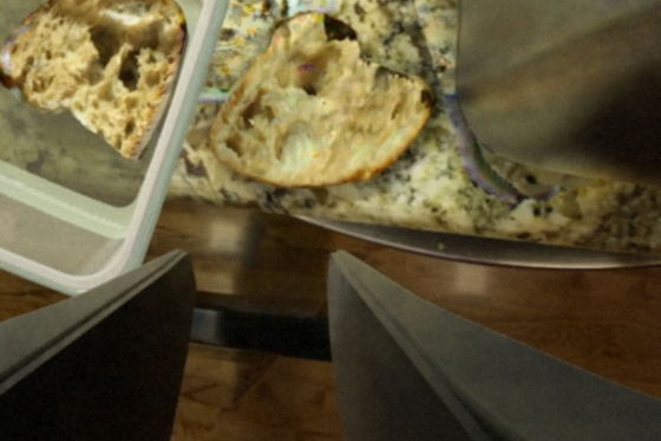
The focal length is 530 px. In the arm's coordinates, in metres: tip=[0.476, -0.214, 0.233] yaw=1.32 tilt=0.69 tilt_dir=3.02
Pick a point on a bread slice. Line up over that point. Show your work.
Bread slice: pixel (322, 128)
Where the gripper would land: (310, 187)
Error right in the picture ~ 0.006 m
Error up in the picture ~ 0.029 m
Picture right, in the arm's axes = (cos(yaw), sin(yaw)) = (cos(1.32), sin(1.32)) = (0.248, 0.969)
Picture up, in the arm's axes = (-sin(yaw), cos(yaw)) = (-0.969, 0.248)
Move = error right * picture right + error up * picture up = 0.006 * (0.248, 0.969) + 0.029 * (-0.969, 0.248) = (-0.027, 0.013) m
Target = tip + move = (0.476, -0.214) + (-0.027, 0.013) = (0.449, -0.201) m
Length of the move = sqrt((-0.027)**2 + 0.013**2) = 0.030 m
Lined up before the move (within 0.02 m)? 0.030 >= 0.02, so no
